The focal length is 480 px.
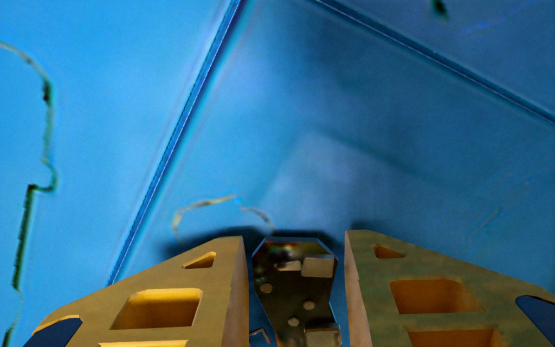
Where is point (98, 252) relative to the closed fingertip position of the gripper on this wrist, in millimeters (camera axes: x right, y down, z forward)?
(-41, 2, 7)

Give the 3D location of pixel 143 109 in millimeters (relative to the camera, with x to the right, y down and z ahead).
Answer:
(-22, -11, 81)

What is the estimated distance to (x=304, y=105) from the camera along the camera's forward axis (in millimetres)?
80

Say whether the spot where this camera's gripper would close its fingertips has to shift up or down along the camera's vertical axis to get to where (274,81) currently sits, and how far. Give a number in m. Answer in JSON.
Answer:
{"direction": "up", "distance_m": 0.029}

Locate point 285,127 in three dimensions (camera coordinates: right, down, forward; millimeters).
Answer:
(1, -8, 83)

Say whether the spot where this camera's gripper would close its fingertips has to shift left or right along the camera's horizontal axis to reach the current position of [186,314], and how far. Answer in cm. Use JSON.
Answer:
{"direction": "left", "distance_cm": 1.7}

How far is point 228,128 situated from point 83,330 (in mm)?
39

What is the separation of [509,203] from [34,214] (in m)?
0.09

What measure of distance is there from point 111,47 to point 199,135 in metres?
0.02

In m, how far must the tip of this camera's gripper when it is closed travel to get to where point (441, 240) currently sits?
0.03

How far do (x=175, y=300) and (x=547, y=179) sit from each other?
0.07 meters

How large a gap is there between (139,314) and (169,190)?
0.085 feet

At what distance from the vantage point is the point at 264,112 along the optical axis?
0.08 metres

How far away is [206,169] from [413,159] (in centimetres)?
3.8

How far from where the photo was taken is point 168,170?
0.09 m

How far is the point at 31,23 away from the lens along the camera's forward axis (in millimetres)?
72

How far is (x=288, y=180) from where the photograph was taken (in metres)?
0.09

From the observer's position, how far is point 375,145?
0.09 m

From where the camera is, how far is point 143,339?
6.0cm

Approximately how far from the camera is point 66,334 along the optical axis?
0.06 metres

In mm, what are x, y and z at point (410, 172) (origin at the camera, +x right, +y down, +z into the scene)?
(24, 0, 89)

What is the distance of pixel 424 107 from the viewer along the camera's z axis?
0.08 m
